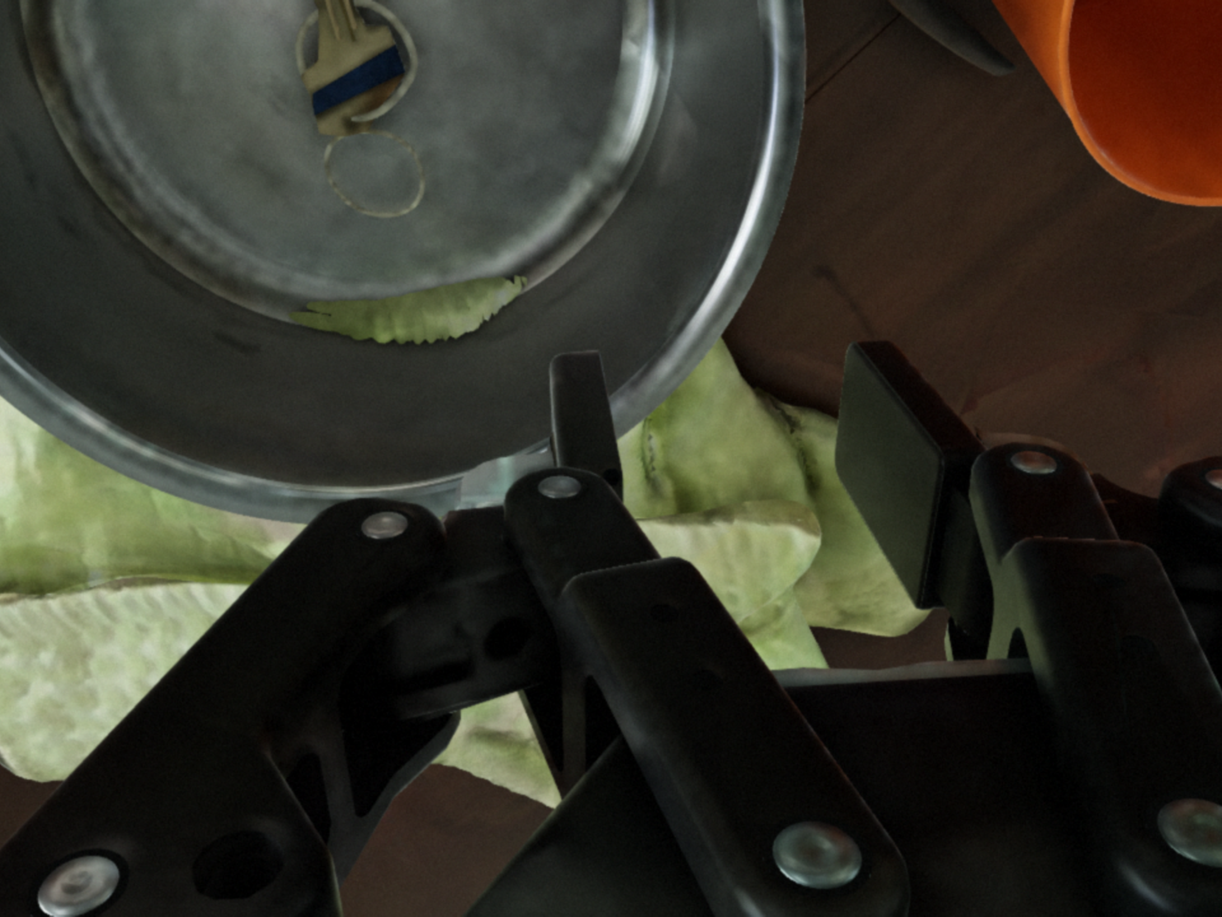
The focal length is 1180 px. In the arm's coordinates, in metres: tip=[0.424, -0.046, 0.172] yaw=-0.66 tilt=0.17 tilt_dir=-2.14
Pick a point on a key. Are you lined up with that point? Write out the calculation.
Key: at (346, 77)
Going straight down, the gripper lands at: (620, 101)
Error right in the picture ≈ -0.059 m
Error up in the picture ≈ 0.010 m
Picture right, in the arm's axes = (cos(yaw), sin(yaw)) = (cos(-0.66), sin(-0.66)) = (0.790, -0.613)
Picture up, in the arm's axes = (-sin(yaw), cos(yaw)) = (0.613, 0.790)
Move = error right · picture right + error up · picture up = -0.059 · (0.790, -0.613) + 0.010 · (0.613, 0.790) = (-0.040, 0.044) m
Goal = tip + move = (0.424, -0.046) + (-0.040, 0.044) = (0.384, -0.002) m
Length of the move = √((-0.040)² + 0.044²) = 0.059 m
Lined up (within 0.02 m)? 0.059 ≥ 0.02, so no
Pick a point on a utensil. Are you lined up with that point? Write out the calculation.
Utensil: at (941, 17)
Going straight down, the gripper lands at: (620, 101)
Error right in the picture ≈ 0.066 m
Error up in the picture ≈ 0.019 m
Picture right, in the arm's axes = (cos(yaw), sin(yaw)) = (cos(-0.66), sin(-0.66)) = (0.790, -0.613)
Picture up, in the arm's axes = (-sin(yaw), cos(yaw)) = (0.613, 0.790)
Move = error right · picture right + error up · picture up = 0.066 · (0.790, -0.613) + 0.019 · (0.613, 0.790) = (0.064, -0.025) m
Goal = tip + move = (0.424, -0.046) + (0.064, -0.025) = (0.488, -0.071) m
Length of the move = √(0.064² + (-0.025)²) = 0.069 m
Lined up (within 0.02 m)? 0.069 ≥ 0.02, so no
